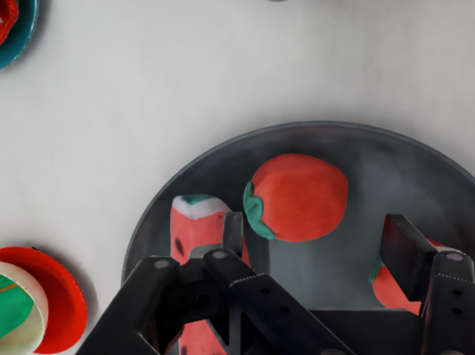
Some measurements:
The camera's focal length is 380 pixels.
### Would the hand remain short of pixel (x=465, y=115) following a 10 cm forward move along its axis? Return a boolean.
False

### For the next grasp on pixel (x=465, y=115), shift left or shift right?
With respect to the fingers, pixel (x=465, y=115) is located on the right.

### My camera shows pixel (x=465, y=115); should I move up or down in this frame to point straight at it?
For pointing at pixel (x=465, y=115), the required shift in the wrist image is up.

